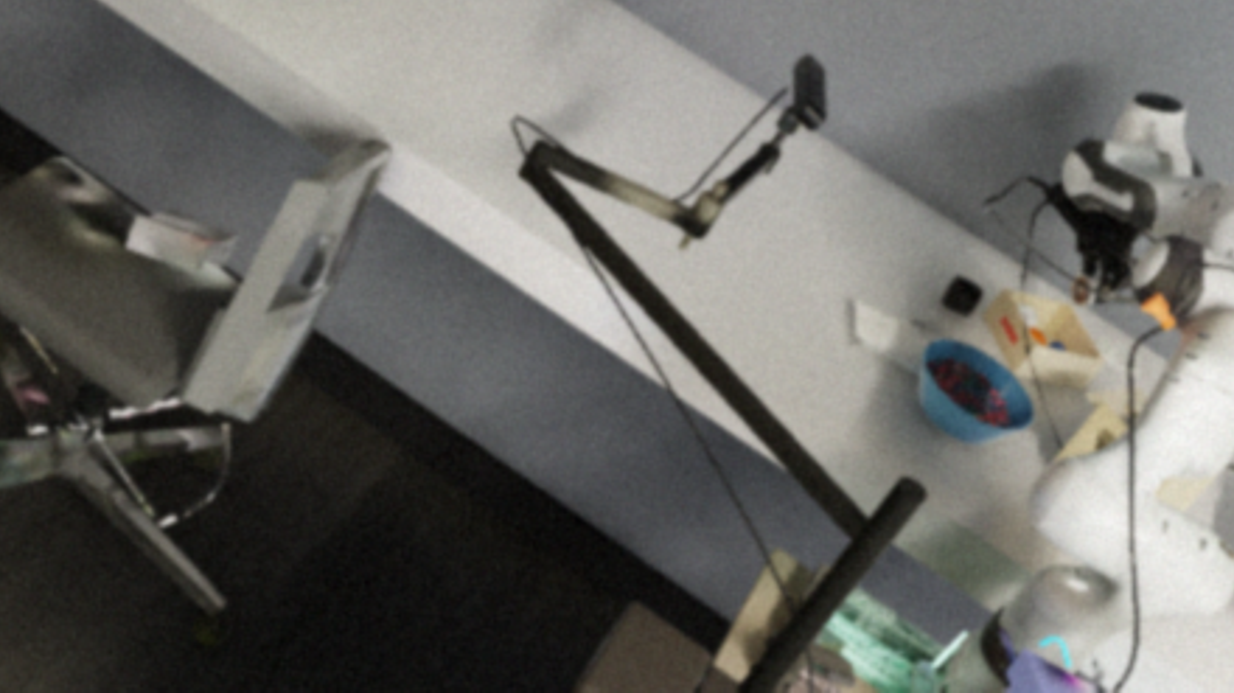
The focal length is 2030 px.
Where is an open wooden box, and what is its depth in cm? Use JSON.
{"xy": [1069, 332], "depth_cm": 316.5}
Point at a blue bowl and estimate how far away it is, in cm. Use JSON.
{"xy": [1008, 382], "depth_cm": 293.2}
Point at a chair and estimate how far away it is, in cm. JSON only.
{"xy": [130, 312], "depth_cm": 290.8}
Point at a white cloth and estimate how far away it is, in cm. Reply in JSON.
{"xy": [912, 343], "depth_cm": 300.7}
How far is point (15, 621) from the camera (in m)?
3.314
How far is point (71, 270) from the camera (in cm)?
292.7
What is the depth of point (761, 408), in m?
2.278
